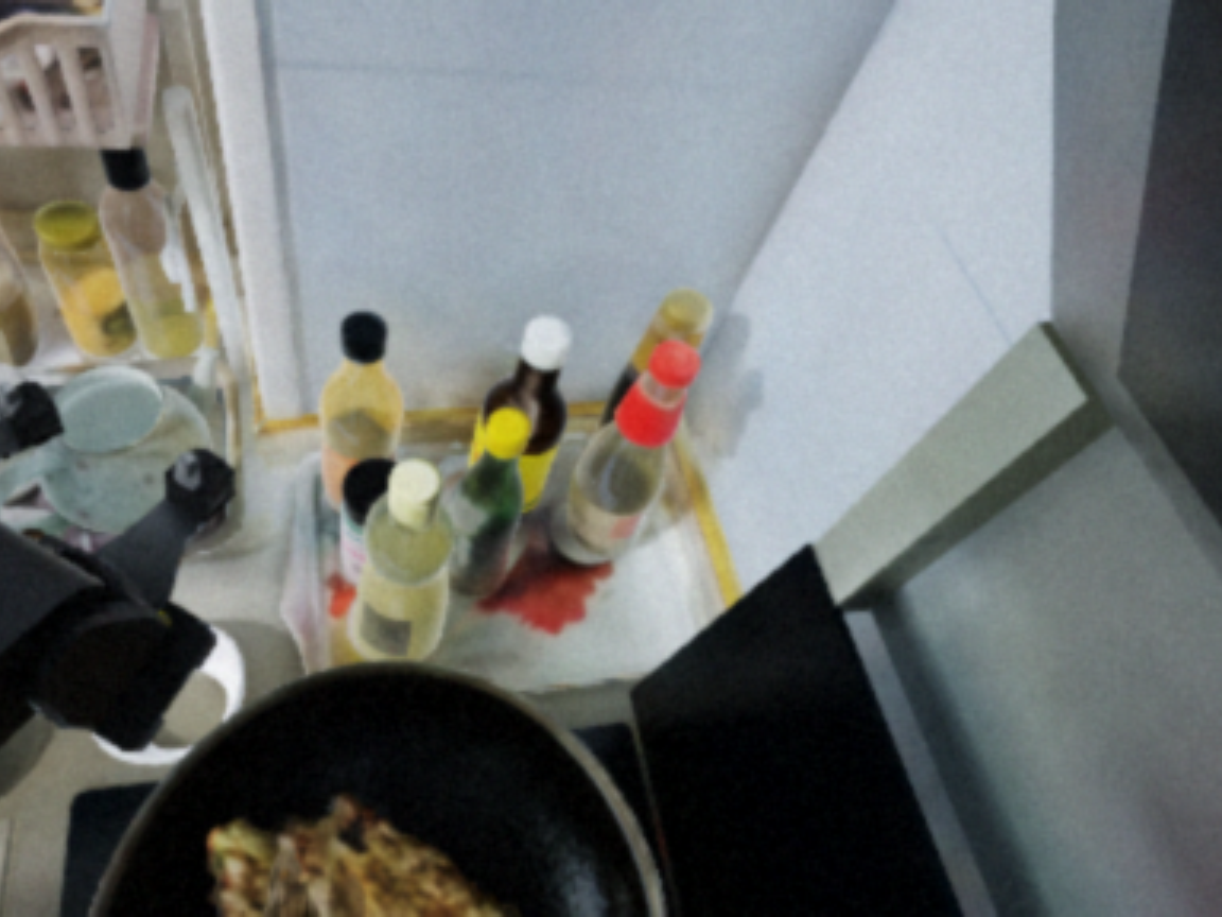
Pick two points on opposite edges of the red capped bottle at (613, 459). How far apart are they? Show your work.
True size ≈ 6.8 cm
Edge pixels: (587, 446), (661, 483)
Size in the image = √((661 − 587)² + (483 − 446)²) = 83 px
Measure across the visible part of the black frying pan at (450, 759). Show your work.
True size ≈ 28.1 cm
Edge pixels: (155, 788), (617, 788)
Size in the image = 617 − 155 = 462 px
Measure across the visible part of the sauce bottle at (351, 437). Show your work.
True size ≈ 5.9 cm
Edge pixels: (321, 437), (396, 437)
Size in the image = 396 − 321 = 75 px
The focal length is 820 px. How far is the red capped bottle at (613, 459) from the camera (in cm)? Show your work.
Distance from the camera = focal length × true size ÷ size in the image = 820 × 6.8 ÷ 83 = 67.2 cm
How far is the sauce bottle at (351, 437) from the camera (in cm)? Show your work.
Distance from the camera = focal length × true size ÷ size in the image = 820 × 5.9 ÷ 75 = 64.5 cm
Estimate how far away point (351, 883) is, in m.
0.536
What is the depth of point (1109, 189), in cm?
22.7
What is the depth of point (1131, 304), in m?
0.215
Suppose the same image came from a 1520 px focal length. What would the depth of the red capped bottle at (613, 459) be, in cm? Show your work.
Distance from the camera = focal length × true size ÷ size in the image = 1520 × 6.8 ÷ 83 = 124.5 cm
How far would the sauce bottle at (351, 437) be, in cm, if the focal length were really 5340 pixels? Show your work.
Distance from the camera = focal length × true size ÷ size in the image = 5340 × 5.9 ÷ 75 = 420.1 cm
